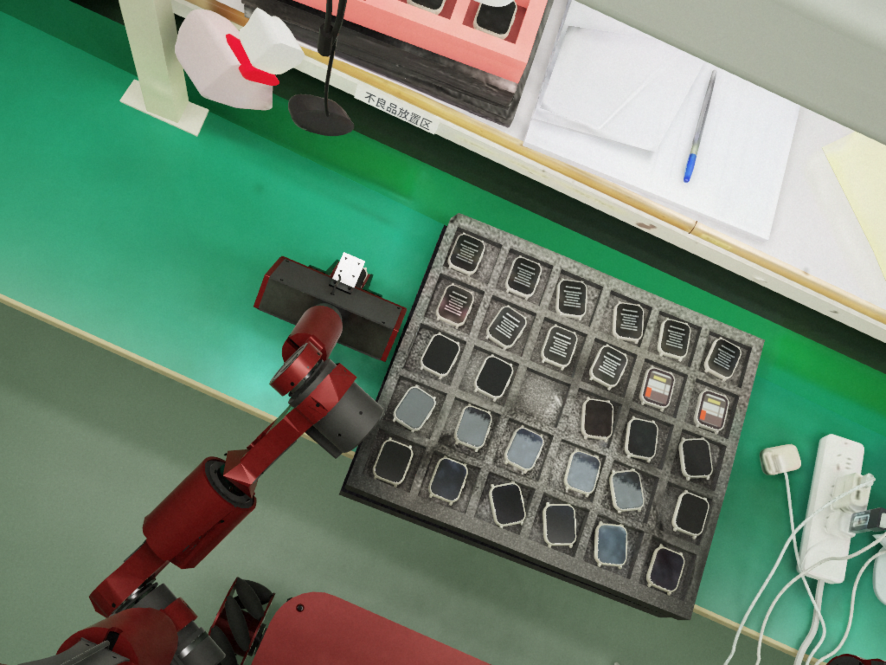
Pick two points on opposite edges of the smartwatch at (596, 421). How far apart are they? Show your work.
Physical size ≈ 4.8 cm
Edge pixels: (595, 438), (599, 400)
Apparent size = √((599 - 595)² + (438 - 400)²) = 38 px
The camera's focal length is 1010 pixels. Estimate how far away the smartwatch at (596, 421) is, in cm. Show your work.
Depth = focal length · physical size / apparent size = 1010 · 4.8 / 38 = 127.6 cm
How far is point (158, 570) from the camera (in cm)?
107.2
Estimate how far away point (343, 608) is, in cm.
159.5
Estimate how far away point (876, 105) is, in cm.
30.0
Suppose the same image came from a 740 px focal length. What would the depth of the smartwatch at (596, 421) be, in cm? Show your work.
Depth = focal length · physical size / apparent size = 740 · 4.8 / 38 = 93.5 cm
